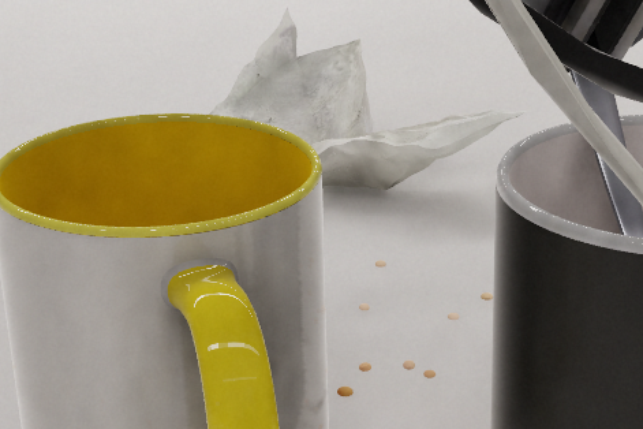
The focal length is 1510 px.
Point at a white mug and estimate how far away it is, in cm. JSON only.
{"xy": [148, 411], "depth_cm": 36.1}
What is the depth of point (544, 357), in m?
0.351
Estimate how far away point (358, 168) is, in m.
0.620
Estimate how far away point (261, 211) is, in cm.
35.1
